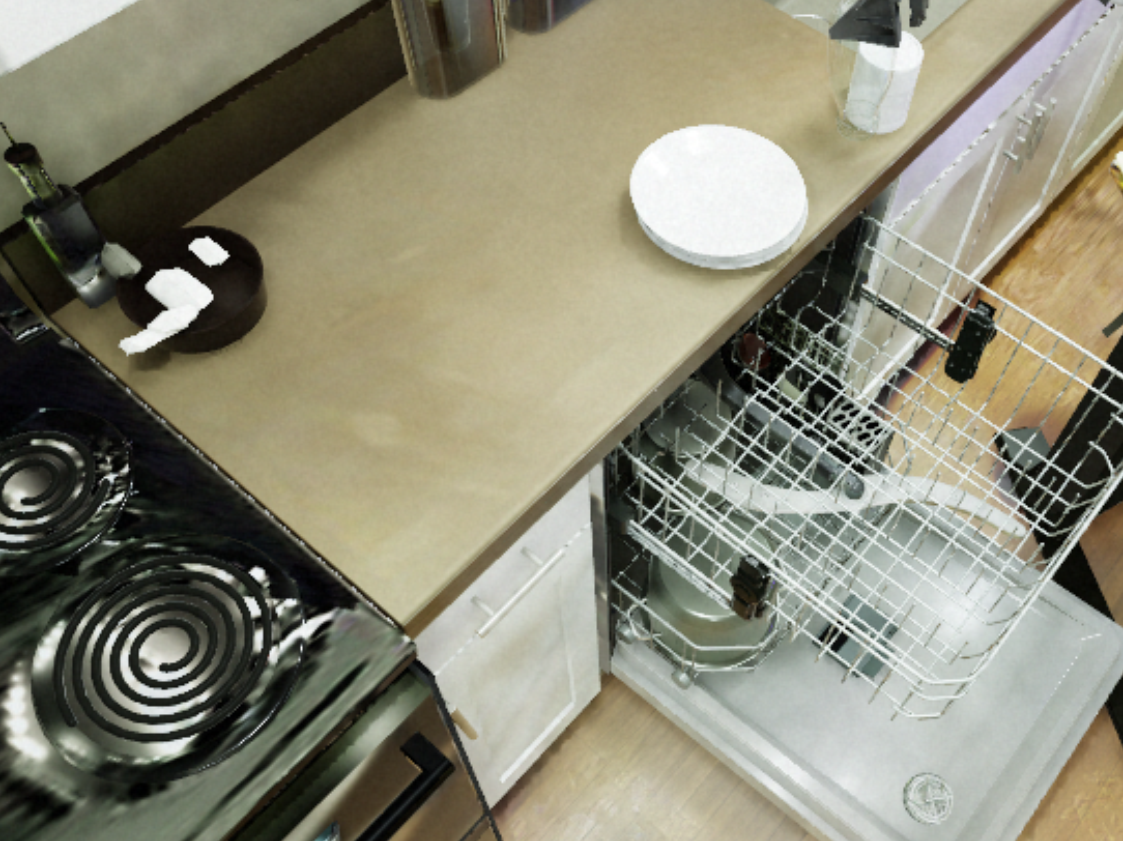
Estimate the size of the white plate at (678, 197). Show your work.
Physical size ≈ 20.5 cm
Edges: (629, 191), (805, 191)
Apparent size = 805 - 629 = 176 px
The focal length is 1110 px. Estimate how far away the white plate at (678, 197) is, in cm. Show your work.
Depth = focal length * physical size / apparent size = 1110 * 20.5 / 176 = 129.3 cm
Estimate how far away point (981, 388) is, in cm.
234.5
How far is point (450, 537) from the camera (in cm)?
110.0
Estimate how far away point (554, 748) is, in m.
1.923
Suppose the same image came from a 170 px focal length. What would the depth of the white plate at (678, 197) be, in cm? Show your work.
Depth = focal length * physical size / apparent size = 170 * 20.5 / 176 = 19.8 cm
